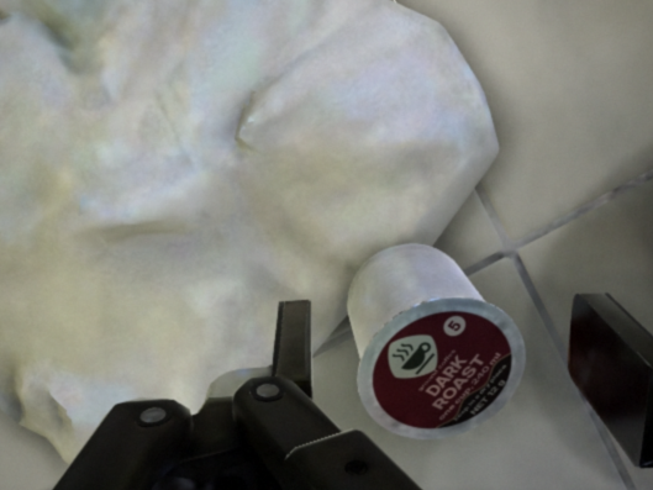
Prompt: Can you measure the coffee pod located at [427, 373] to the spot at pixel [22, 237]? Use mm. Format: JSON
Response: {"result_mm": 133}

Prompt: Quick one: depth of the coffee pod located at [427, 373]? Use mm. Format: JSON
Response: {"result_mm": 199}

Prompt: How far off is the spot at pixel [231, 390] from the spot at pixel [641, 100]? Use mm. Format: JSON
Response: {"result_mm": 184}

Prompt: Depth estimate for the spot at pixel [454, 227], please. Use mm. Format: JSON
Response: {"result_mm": 245}

